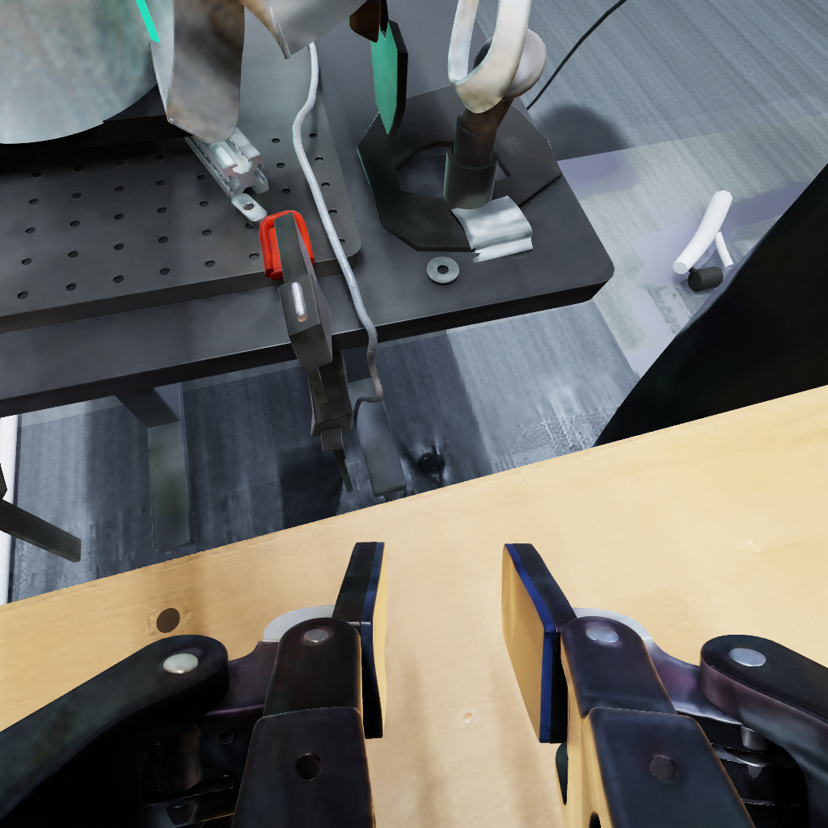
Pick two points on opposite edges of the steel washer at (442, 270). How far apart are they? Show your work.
True size: about 2.0 cm
Edges: (426, 270), (459, 270)
Apparent size = 459 - 426 = 33 px
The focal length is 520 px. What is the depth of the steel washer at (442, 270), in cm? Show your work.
Depth = focal length * true size / apparent size = 520 * 2.0 / 33 = 31.5 cm
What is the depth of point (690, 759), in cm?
5.0
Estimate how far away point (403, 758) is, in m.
0.190
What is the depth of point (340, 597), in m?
0.094
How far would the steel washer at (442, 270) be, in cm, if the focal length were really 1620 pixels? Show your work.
Depth = focal length * true size / apparent size = 1620 * 2.0 / 33 = 98.2 cm
